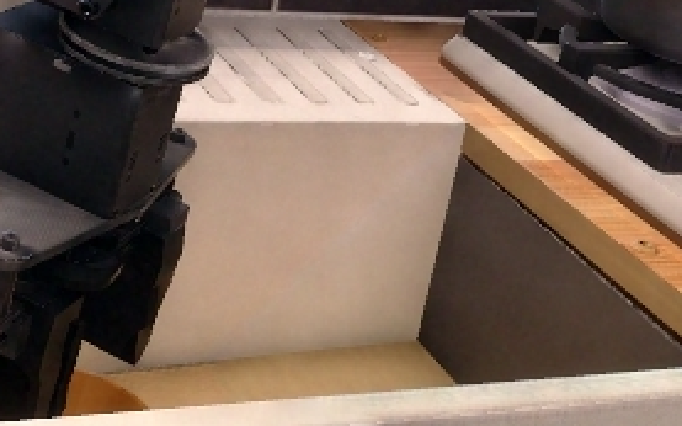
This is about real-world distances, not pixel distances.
[request] Work out how far pixel (306, 318) is from pixel (665, 144).
[reply] ~5.7 inches
[request] At what distance from the camera does pixel (222, 311) appear?
[reply] ~19.6 inches
[request] Who is nearer to the camera, pixel (611, 57) or pixel (537, 405)?
[reply] pixel (537, 405)
